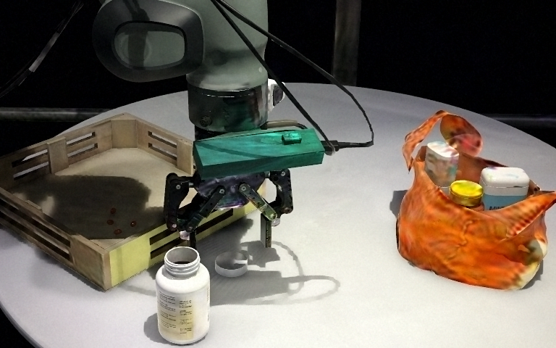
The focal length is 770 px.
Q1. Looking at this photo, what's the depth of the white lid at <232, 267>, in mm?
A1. 924

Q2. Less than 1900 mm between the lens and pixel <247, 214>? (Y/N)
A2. Y

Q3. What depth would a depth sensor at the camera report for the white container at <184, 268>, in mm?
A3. 777

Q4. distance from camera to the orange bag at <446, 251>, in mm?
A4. 925

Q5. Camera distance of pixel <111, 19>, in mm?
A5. 750

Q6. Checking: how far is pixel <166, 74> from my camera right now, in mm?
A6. 775

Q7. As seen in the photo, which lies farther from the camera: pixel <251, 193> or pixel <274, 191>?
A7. pixel <274, 191>

